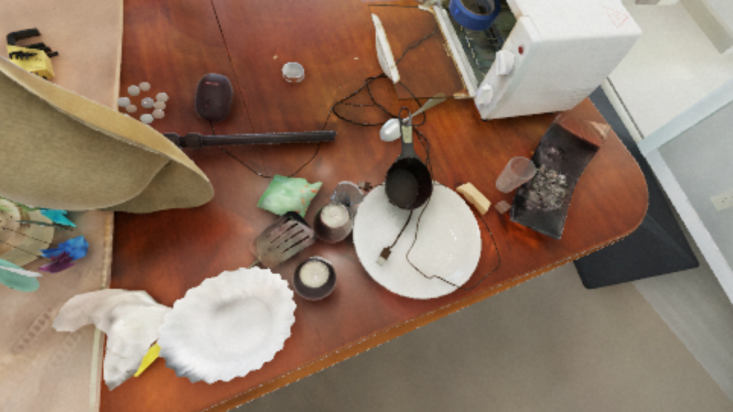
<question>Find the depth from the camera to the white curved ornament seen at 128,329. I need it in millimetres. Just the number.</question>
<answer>395</answer>
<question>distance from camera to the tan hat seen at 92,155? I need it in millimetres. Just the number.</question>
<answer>405</answer>
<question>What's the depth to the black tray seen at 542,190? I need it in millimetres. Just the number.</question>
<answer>632</answer>
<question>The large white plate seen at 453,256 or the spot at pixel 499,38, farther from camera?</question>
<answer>spot at pixel 499,38</answer>
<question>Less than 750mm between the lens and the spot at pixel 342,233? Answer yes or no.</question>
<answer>yes</answer>
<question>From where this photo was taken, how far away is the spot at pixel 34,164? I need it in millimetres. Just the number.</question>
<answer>373</answer>
